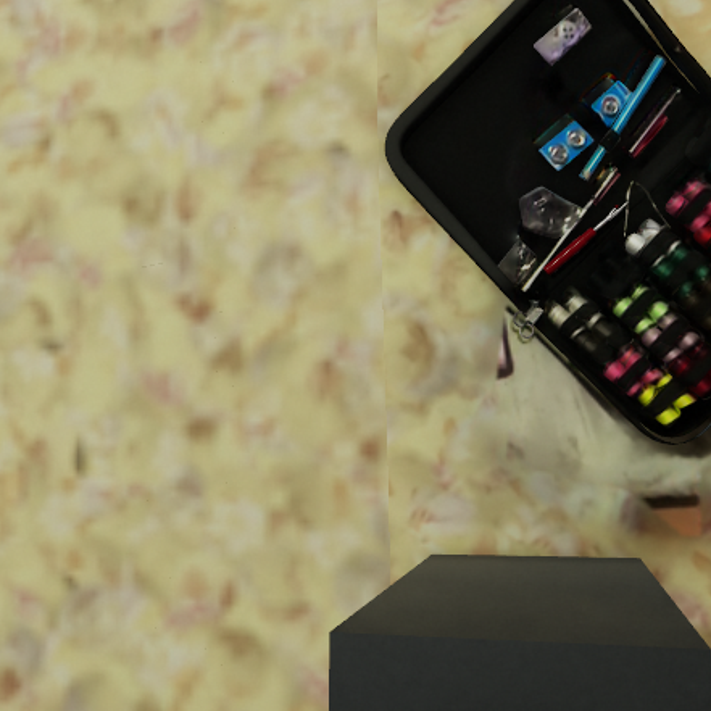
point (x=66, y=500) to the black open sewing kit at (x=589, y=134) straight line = 46.2 centimetres
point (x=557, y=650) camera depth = 22.3 centimetres
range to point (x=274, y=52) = 50.1 centimetres
